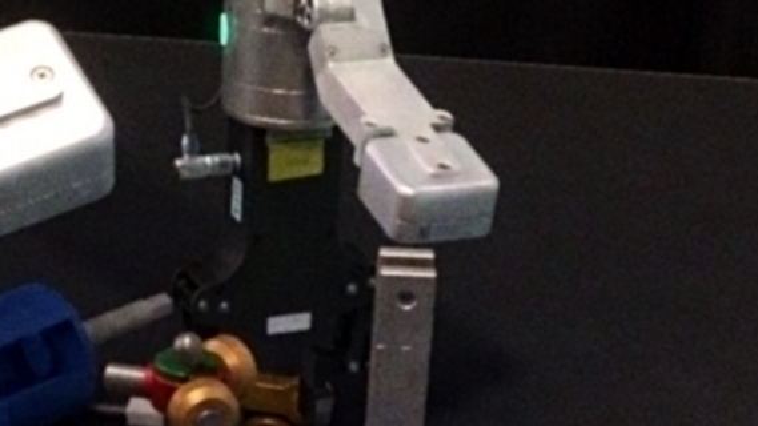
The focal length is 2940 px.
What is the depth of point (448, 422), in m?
1.349
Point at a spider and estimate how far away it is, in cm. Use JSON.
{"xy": [159, 388], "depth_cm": 107.1}
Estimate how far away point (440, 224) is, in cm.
110.1
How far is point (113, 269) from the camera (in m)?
1.478
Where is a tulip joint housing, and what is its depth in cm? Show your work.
Position in the image: (31, 376)
Endpoints: (27, 285), (76, 412)
Apparent span = sqrt((76 - 27)^2 + (412 - 285)^2) = 136 px
Physical span ≈ 6.1 cm
Depth = focal length * physical span / apparent span = 2940 * 6.1 / 136 = 131.9 cm
